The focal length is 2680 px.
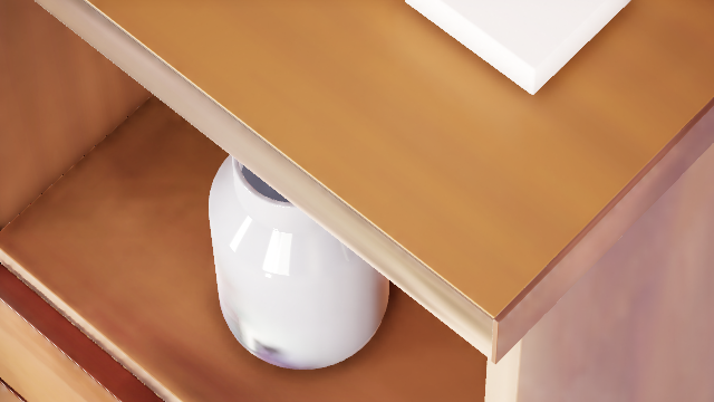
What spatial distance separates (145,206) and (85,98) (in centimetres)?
6.7

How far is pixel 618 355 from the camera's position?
1122 millimetres

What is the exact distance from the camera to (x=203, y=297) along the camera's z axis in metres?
1.396

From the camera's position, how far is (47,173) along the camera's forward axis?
1421 millimetres

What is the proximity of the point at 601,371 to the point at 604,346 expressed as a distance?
2.4cm

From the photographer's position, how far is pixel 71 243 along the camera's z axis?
4.638ft

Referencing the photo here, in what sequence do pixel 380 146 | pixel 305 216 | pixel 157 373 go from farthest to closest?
1. pixel 157 373
2. pixel 305 216
3. pixel 380 146

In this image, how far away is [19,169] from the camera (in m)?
1.394

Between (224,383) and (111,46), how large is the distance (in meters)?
0.360

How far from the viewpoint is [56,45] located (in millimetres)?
1345

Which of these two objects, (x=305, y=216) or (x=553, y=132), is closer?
(x=553, y=132)

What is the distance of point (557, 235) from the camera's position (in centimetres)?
97.7

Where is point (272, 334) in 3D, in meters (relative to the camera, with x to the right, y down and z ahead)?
(-0.042, 0.067, 1.340)

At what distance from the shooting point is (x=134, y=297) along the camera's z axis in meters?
1.397

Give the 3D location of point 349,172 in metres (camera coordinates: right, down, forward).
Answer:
(-0.003, -0.011, 0.992)

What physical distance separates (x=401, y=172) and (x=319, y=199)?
1.30 inches

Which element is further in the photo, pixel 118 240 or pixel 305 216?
pixel 118 240

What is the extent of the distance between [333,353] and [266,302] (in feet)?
0.206

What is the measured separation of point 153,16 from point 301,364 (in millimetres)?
371

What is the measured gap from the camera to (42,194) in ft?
4.689

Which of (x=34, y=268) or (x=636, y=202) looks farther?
(x=34, y=268)

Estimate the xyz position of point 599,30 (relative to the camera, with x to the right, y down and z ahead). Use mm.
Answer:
(92, -65, 1023)

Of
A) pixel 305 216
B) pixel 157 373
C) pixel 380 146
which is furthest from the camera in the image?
pixel 157 373
